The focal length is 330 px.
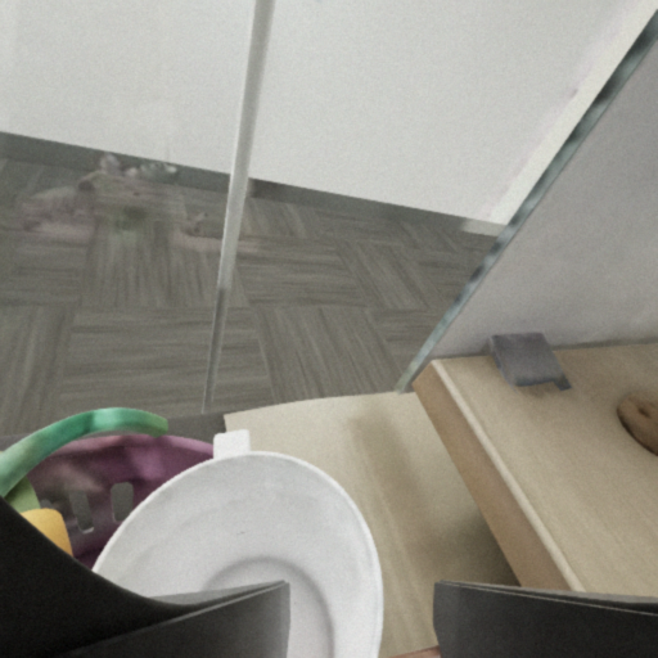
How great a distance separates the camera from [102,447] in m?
0.157

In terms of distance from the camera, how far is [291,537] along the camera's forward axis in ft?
0.441

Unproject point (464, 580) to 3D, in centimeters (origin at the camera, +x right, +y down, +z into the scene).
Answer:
(10.3, 19.1, 25.4)

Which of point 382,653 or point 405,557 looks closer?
point 382,653

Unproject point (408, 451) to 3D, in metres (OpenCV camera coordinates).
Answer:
(0.075, 0.116, 0.316)

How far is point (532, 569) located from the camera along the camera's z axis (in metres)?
0.149

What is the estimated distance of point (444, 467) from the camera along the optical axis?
0.317 metres

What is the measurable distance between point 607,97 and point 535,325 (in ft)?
0.480

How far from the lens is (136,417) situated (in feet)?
0.481

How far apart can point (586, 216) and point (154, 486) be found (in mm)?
264

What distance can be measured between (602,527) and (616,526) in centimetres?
1.0

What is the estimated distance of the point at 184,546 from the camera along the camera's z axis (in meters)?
0.115

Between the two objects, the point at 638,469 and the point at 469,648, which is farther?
the point at 638,469

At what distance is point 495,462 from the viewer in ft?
0.543

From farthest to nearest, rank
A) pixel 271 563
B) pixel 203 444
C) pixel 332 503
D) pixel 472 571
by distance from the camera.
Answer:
pixel 472 571
pixel 203 444
pixel 271 563
pixel 332 503

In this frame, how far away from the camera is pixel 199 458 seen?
17.6cm

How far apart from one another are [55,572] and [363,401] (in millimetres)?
333

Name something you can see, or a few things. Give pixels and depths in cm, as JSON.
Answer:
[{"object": "gray small block", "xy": [514, 352], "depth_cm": 22.4}]
